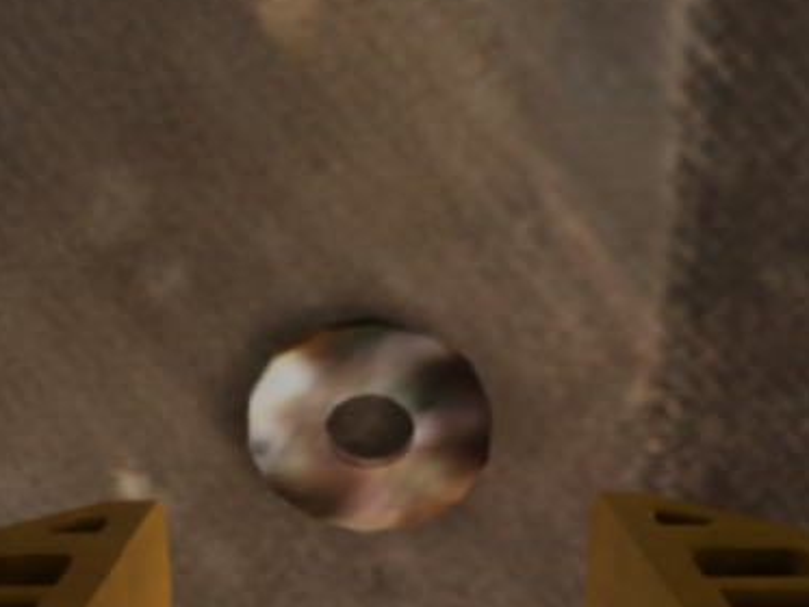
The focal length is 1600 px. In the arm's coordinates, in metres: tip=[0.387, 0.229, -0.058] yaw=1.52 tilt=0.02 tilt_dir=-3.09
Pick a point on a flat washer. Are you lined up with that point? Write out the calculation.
Flat washer: at (367, 345)
Going straight down, the gripper lands at: (380, 407)
Gap right in the picture ≈ -0.002 m
Gap up in the picture ≈ 0.010 m
Picture right, in the arm's axes = (cos(yaw), sin(yaw)) = (cos(1.52), sin(1.52)) = (0.051, 0.999)
Picture up, in the arm's axes = (-sin(yaw), cos(yaw)) = (-0.999, 0.051)
Move = gap right · picture right + gap up · picture up = -0.002 · (0.051, 0.999) + 0.010 · (-0.999, 0.051) = (-0.010, -0.001) m
Target = tip + move = (0.387, 0.229) + (-0.010, -0.001) = (0.377, 0.228) m
Distance to move = √((-0.010)² + (-0.001)²) = 0.010 m
Lined up (within 0.02 m)? 0.010 < 0.02, so yes
